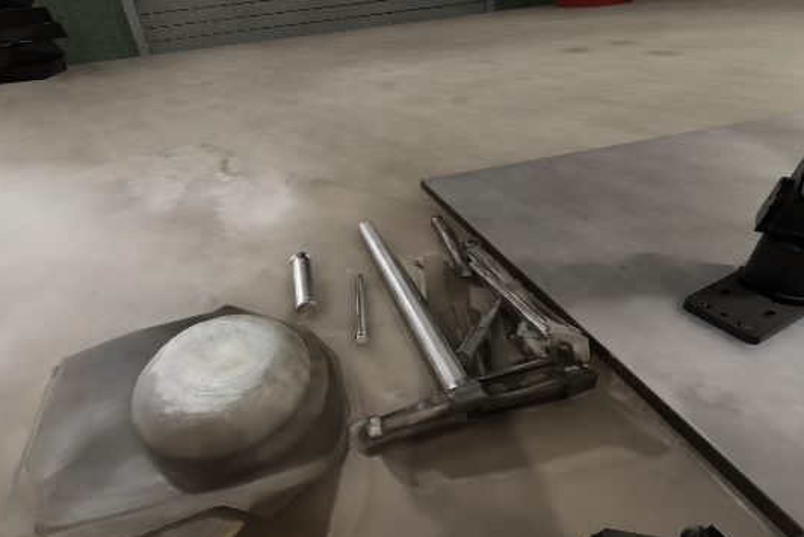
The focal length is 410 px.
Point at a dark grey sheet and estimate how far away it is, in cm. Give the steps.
Position in the image: (83, 430)
Endpoints: (28, 452), (347, 390)
Span in the image = √((347 − 28)² + (452 − 390)²) = 325 px
Physical span ≈ 27.9 cm
Distance from the camera = focal length × physical span ÷ span in the image = 410 × 27.9 ÷ 325 = 35.2 cm
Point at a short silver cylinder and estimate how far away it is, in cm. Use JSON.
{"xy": [301, 277], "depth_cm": 53.1}
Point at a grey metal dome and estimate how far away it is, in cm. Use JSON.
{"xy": [224, 374], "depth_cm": 36.2}
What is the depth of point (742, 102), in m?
1.022
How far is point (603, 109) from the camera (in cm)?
107.3
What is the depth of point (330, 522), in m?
0.312
